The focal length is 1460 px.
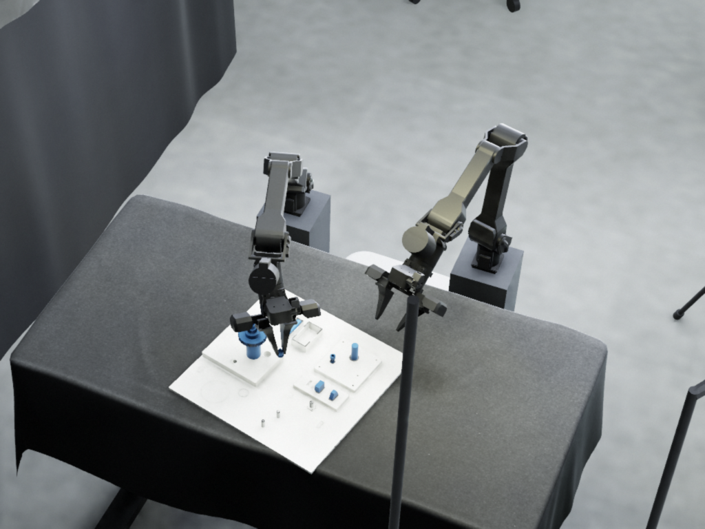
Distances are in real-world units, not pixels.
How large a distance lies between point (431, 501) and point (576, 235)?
5.924 ft

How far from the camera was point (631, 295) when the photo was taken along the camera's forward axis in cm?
443.9

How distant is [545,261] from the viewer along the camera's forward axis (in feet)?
14.858

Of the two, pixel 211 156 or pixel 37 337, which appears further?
pixel 211 156

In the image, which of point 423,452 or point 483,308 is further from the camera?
point 483,308

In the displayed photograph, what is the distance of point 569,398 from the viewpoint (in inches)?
125.66

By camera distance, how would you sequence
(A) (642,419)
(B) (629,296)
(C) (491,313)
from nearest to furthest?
(C) (491,313) → (A) (642,419) → (B) (629,296)

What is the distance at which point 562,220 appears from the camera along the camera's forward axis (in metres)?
4.659

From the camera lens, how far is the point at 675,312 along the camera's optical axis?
435.7cm

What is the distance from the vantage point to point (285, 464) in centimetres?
306.1

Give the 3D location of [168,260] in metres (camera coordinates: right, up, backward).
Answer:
(-0.435, 0.009, -3.449)

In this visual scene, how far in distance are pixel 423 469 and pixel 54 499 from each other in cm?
125.5

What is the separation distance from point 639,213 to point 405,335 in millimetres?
2968

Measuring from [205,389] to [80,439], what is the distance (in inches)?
13.83

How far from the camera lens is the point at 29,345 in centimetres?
325.6

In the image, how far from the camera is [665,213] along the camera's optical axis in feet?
15.404

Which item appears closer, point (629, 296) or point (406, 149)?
point (629, 296)

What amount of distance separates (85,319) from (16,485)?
79.4cm

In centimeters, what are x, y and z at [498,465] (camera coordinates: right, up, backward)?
(30.7, -42.2, -306.1)

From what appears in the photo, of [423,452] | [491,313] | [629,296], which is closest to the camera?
[423,452]

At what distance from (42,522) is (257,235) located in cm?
123.8

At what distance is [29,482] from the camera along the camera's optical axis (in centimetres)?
389.8

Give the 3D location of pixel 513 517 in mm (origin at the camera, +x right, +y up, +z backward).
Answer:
(329, -515, -2971)
